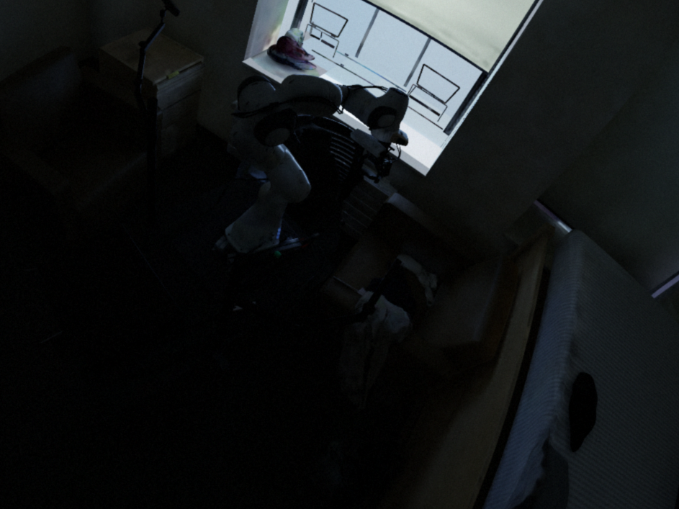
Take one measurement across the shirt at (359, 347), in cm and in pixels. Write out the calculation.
Real size ≈ 21.0 cm
Opposite edges: (341, 337), (384, 362)
Size in pixels = √((384 - 341)² + (362 - 337)²) = 50 px
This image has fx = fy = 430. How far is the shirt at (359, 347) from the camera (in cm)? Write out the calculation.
Depth = focal length · real size / size in pixels = 430 · 21.0 / 50 = 180.6 cm
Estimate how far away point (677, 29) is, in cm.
104.0
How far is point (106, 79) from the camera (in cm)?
209.0
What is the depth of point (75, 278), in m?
1.30
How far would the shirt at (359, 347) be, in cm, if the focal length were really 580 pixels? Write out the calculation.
Depth = focal length · real size / size in pixels = 580 · 21.0 / 50 = 243.6 cm
